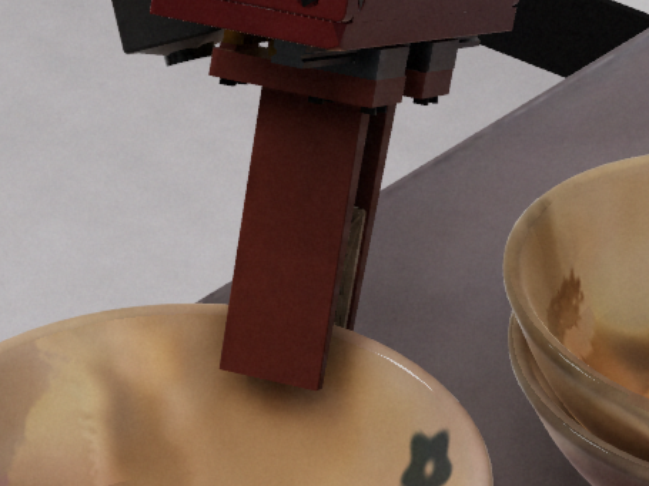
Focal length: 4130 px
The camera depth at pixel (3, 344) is 0.917 meters.
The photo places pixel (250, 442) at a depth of 0.928 meters.
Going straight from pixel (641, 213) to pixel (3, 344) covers 0.196 meters.
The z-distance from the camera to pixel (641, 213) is 1.038 meters.
